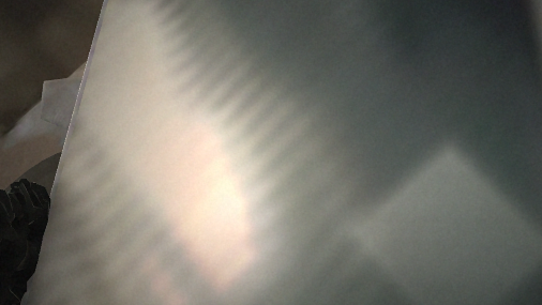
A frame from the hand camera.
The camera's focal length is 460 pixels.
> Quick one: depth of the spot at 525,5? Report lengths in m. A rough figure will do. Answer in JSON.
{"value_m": 0.06}
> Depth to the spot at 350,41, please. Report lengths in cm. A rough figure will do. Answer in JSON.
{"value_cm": 6}
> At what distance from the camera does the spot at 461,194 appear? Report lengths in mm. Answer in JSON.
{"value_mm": 52}
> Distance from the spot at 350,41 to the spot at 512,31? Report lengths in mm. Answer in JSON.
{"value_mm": 21}
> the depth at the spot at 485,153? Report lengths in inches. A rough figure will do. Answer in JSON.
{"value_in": 2}
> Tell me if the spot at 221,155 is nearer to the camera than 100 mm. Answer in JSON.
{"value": true}
